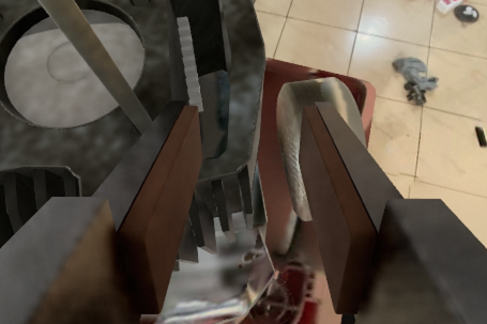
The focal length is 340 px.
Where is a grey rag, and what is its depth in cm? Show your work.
Location: (408, 75)
Opposite edges: (396, 58), (428, 94)
Apparent size = sqrt((428 - 396)^2 + (94 - 58)^2) = 48 px
Actual size: about 19.2 cm
Depth = focal length * actual size / apparent size = 340 * 19.2 / 48 = 136.0 cm
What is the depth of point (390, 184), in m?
0.049
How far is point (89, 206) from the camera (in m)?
0.035
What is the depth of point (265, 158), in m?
0.307
